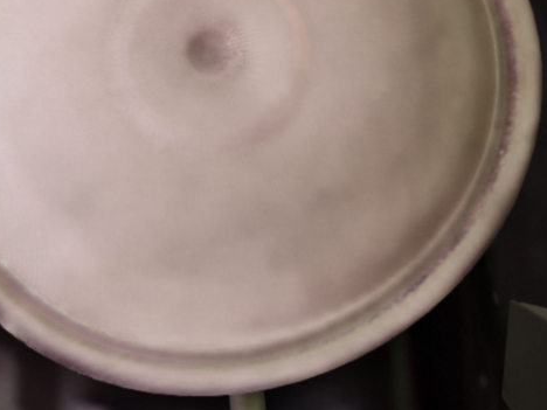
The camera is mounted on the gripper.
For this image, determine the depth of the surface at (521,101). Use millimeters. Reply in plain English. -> From the lens, the surface at (521,101) is about 137 millimeters away.
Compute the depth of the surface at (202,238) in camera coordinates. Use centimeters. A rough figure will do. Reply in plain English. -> The distance from the camera to the surface at (202,238) is 13 centimeters.
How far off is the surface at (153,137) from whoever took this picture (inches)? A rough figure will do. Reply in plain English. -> The surface at (153,137) appears at a camera distance of 5 inches.
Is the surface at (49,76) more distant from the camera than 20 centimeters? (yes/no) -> No
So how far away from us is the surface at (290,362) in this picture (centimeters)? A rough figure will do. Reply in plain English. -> The camera sees the surface at (290,362) at a depth of 13 centimeters.
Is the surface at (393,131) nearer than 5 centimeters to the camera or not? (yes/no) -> No
